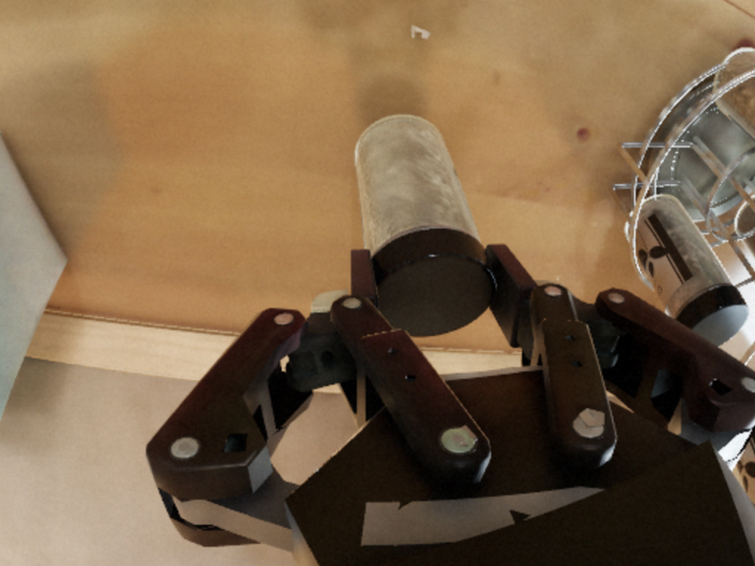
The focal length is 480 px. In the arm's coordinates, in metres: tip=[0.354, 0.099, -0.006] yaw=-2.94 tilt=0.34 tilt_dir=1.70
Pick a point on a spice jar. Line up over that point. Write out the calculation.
Spice jar: at (419, 186)
Spot straight below the gripper: (406, 161)
Gap right in the image ≈ -0.002 m
Gap up in the image ≈ 0.024 m (as if seen from straight overhead; perspective puts the point's pixel below the landing spot)
Image right, in the arm's axes = (cos(yaw), sin(yaw)) = (cos(-2.94), sin(-2.94)) = (-0.980, -0.200)
Image up, in the arm's axes = (-sin(yaw), cos(yaw)) = (0.200, -0.980)
Move = gap right × image right + gap up × image up = -0.002 × (-0.980, -0.200) + 0.024 × (0.200, -0.980) = (0.007, -0.023) m
Goal = tip + move = (0.354, 0.099) + (0.007, -0.023) = (0.361, 0.076) m
Distance to move = √(0.007² + (-0.023)²) = 0.024 m
Lined up before moving (within 0.02 m)? 0.024 ≥ 0.02, so no
